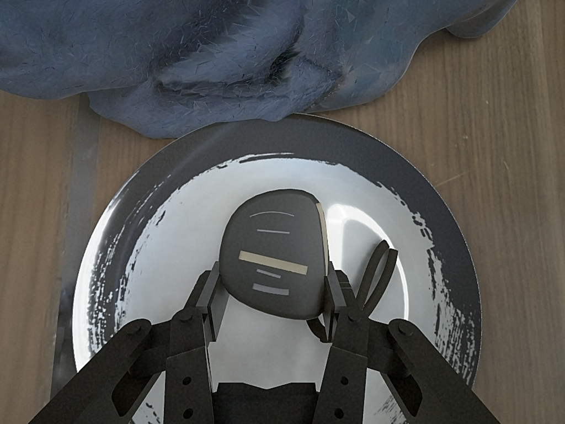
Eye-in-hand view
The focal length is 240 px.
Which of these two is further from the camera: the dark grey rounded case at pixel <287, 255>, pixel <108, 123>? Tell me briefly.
Pixel <108, 123> is further away.
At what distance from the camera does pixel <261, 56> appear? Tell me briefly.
Approximately 0.134 m.
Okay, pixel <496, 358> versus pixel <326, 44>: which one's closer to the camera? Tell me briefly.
Pixel <326, 44> sits closer.
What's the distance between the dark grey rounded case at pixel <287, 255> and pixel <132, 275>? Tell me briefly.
Roughly 0.116 m.
